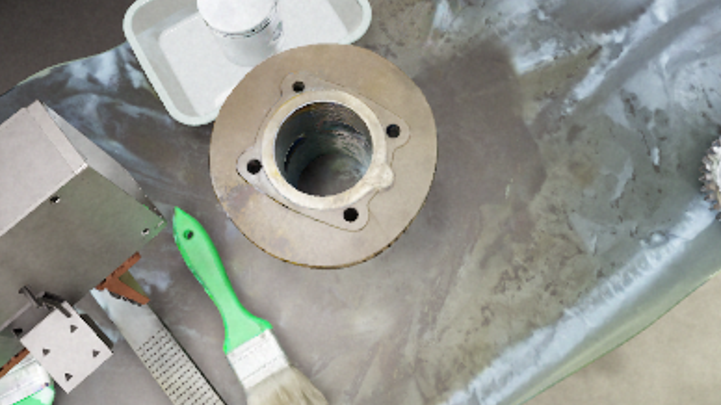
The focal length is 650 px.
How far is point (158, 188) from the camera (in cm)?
48.6
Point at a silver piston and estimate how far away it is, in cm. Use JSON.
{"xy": [253, 30], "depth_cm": 45.3}
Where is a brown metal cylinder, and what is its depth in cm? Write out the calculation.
Pixel: (368, 129)
Opposite edges: (243, 235), (404, 74)
Span in the image = sqrt((404 - 243)^2 + (235 - 74)^2) = 228 px
Physical span ≈ 13.2 cm
Distance from the camera = focal length * physical span / span in the image = 650 * 13.2 / 228 = 37.6 cm
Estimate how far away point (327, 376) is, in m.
0.445
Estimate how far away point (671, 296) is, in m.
0.450
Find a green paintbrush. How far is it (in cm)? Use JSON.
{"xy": [277, 391], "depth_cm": 43.3}
